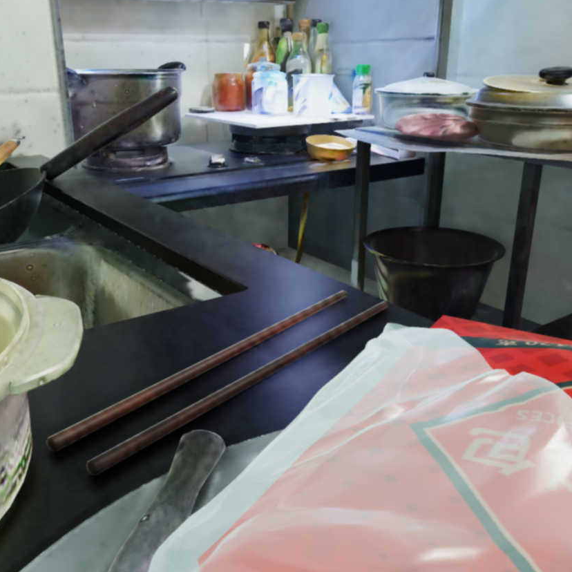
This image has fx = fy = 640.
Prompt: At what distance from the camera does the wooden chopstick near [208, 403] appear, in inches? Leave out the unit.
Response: 12.3

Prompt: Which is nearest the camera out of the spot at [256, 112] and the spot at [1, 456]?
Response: spot at [1, 456]

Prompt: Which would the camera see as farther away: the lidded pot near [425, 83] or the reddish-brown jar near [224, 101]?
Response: reddish-brown jar

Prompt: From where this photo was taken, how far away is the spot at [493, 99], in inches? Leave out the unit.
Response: 46.2

